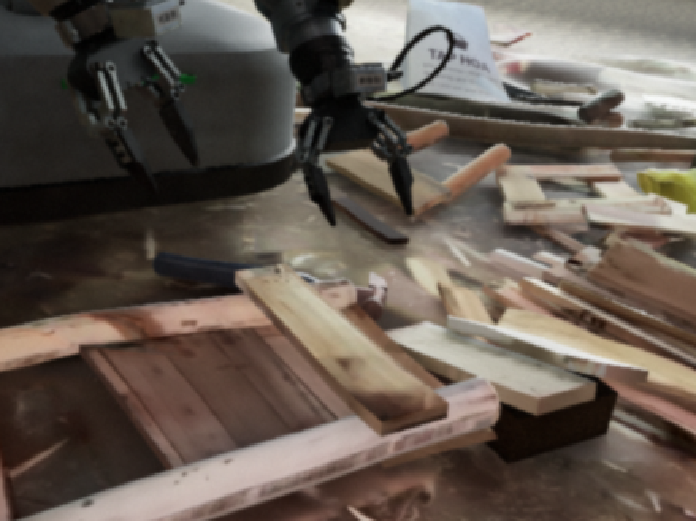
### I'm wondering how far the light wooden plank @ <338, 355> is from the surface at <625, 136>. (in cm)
104.7 cm

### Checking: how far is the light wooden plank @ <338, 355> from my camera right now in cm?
68.3 cm

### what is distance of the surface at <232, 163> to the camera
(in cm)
105.9 cm

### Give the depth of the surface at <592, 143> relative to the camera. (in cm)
154.5 cm

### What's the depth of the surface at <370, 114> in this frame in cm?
81.7 cm

